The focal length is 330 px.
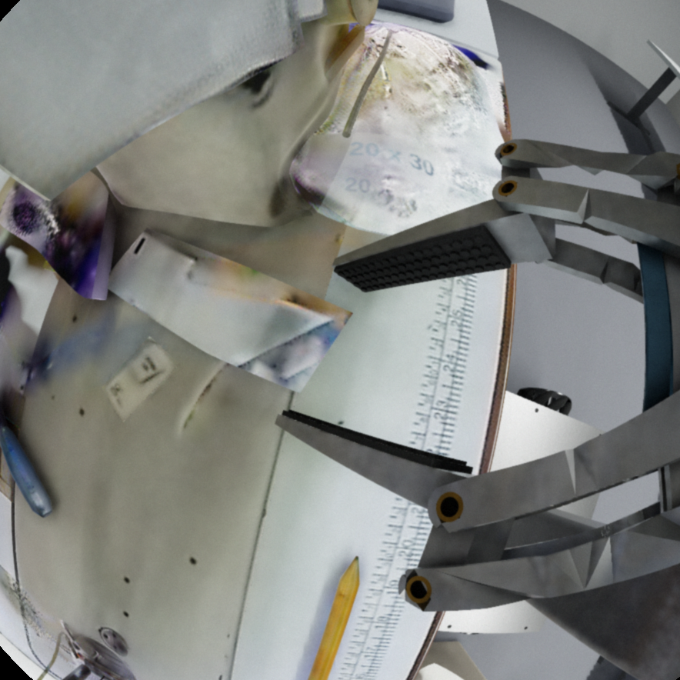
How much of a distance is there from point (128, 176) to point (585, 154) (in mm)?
203

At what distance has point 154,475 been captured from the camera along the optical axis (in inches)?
5.64

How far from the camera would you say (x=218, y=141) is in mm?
109

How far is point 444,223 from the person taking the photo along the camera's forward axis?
0.094 metres

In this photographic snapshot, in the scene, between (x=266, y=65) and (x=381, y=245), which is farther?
(x=381, y=245)

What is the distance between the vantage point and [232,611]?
12.8 cm

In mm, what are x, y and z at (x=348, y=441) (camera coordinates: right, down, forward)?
(2, 28, 89)

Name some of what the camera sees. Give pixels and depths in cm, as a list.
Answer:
- white paper card [252, 302]: 16.4 cm
- dark blue-grey slab [441, 2]: 24.8 cm

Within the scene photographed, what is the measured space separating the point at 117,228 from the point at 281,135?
0.134 metres

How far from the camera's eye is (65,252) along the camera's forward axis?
14.3 centimetres

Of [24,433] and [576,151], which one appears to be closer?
[576,151]

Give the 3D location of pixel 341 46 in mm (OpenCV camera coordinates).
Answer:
(-1, -166, 132)

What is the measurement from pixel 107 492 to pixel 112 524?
1.9 centimetres

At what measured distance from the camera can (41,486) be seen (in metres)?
0.127

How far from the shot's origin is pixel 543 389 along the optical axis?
76.9cm

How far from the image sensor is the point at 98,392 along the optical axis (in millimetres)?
150

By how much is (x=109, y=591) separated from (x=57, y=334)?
165mm
